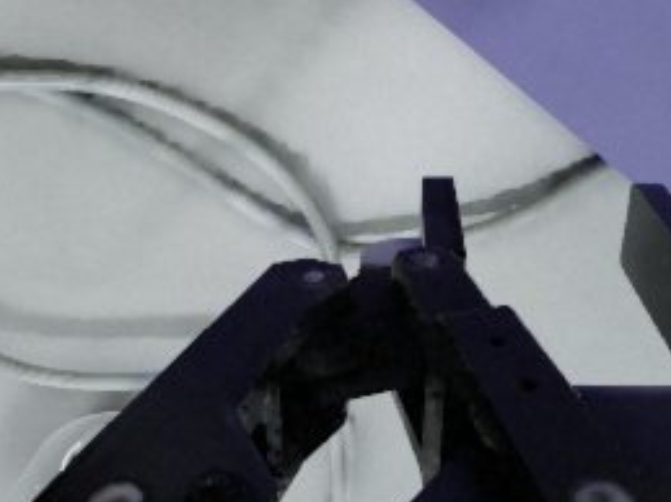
**Question:** Which one is deeper in the image, the spot at pixel (x=413, y=226) or the spot at pixel (x=509, y=29)?
**Answer:** spot at pixel (x=413, y=226)

**Question:** Which one is deeper in the image, the spot at pixel (x=58, y=392) or the spot at pixel (x=99, y=200)?
**Answer:** spot at pixel (x=58, y=392)

**Question:** Which one is deeper in the image, the spot at pixel (x=73, y=53) or the spot at pixel (x=638, y=257)?
**Answer:** spot at pixel (x=73, y=53)

